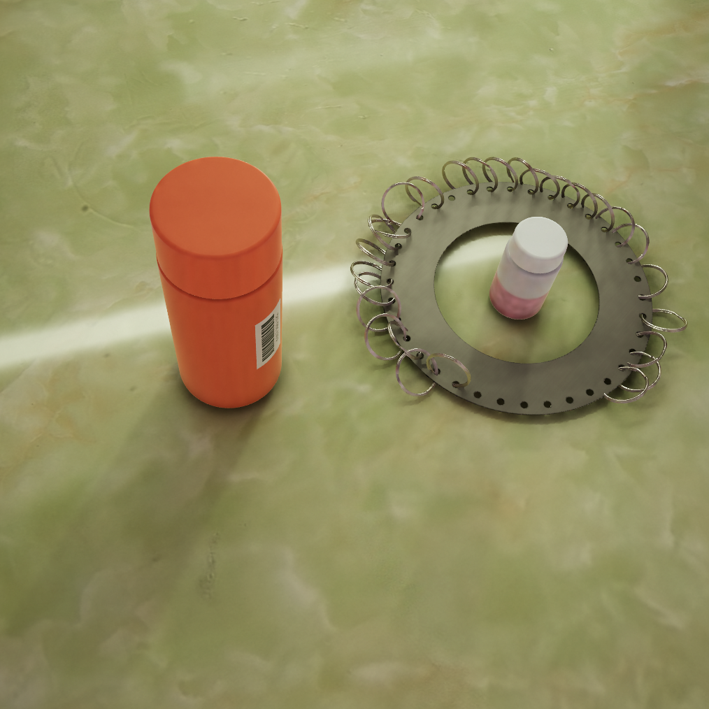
From the viewpoint of this photo, the grey ring at (438, 333) is 43.2 centimeters away.
Looking through the camera, the small white capped bottle at (513, 282) is about 41.9 centimeters away.
Relative to the camera, the orange bottle at (242, 346) sits at a depth of 35.9 centimeters.
Comparing how far the spot at (414, 346) and the spot at (308, 116) are from the camera, the nearer is the spot at (414, 346).
